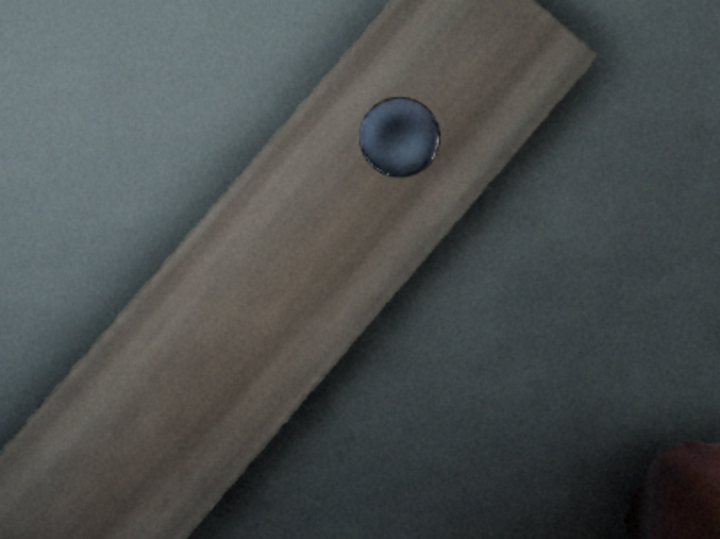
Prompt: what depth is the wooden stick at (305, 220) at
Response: 3.9 inches

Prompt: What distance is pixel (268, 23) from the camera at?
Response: 4.3 inches

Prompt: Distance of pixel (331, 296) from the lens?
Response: 3.9 inches

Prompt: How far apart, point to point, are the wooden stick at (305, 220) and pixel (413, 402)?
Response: 0.8 inches

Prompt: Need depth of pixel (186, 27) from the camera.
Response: 4.3 inches

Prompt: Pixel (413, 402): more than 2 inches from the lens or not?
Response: yes

